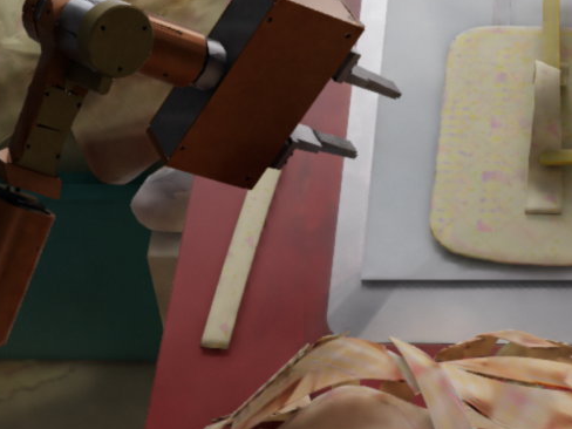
**Question:** How far back from the lens is the cream strip at x=217, y=322 in metres? Just the number.
**Answer:** 1.47

**Question:** depth of the point at x=305, y=325
Report lengths in metres. Just the number.
**Answer:** 1.46

**Question:** Which is at less depth: the point at x=340, y=104 or the point at x=307, y=415?
**Answer:** point at x=307, y=415

**Question:** What distance separates the point at x=162, y=28 from the camera in metres? Just the number.
**Answer:** 1.32

**Question:** Can you tell me which is farther away, the point at x=26, y=24 or the point at x=386, y=58?
**Answer:** point at x=386, y=58

**Question:** Estimate how far from the lens the point at x=485, y=95 is. Report lengths in metres. Just the number.
**Answer:** 1.60

